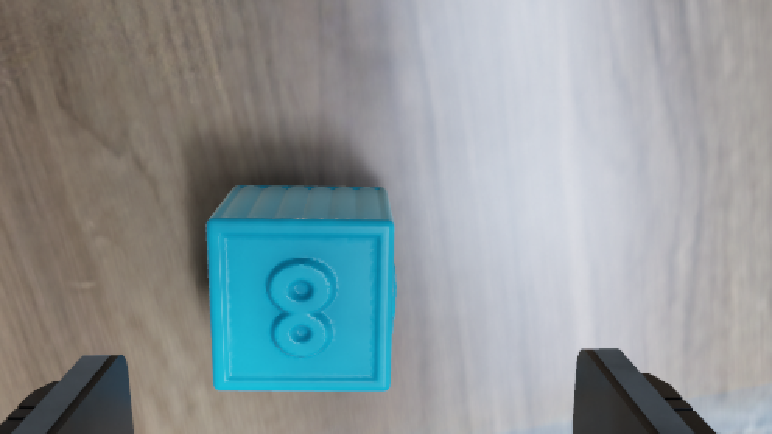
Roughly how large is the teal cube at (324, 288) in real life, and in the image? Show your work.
True size: about 5.5 cm
Opposite edges: (208, 288), (396, 288)
Apparent size = 396 - 208 = 188 px
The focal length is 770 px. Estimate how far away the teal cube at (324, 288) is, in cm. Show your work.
Depth = focal length * true size / apparent size = 770 * 5.5 / 188 = 22.5 cm
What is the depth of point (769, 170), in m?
0.277
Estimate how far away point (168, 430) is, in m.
0.299
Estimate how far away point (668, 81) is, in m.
0.267
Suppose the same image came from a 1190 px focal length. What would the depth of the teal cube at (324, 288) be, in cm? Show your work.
Depth = focal length * true size / apparent size = 1190 * 5.5 / 188 = 34.8 cm
